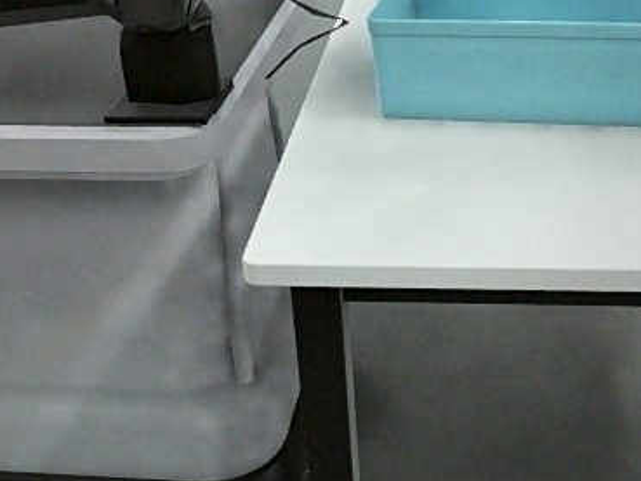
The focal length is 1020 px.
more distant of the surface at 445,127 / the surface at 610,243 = surface at 445,127
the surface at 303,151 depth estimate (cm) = 93
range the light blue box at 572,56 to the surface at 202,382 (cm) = 69
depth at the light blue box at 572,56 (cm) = 91
